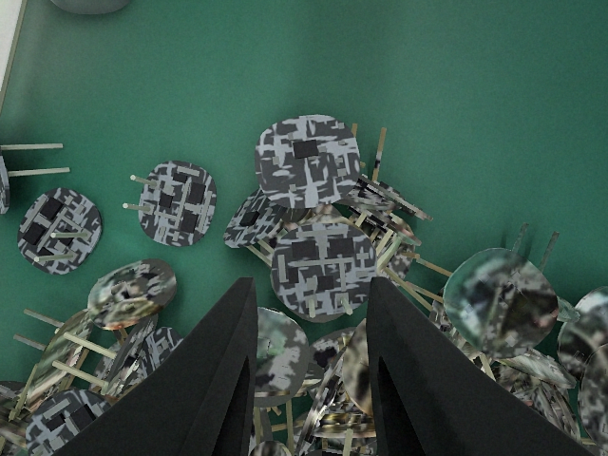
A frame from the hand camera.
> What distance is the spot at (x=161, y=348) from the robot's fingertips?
4.7 cm
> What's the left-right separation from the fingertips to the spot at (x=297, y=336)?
left 0.3 cm
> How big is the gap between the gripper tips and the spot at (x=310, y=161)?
3.5 cm
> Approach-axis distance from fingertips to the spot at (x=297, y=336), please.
0.6 cm
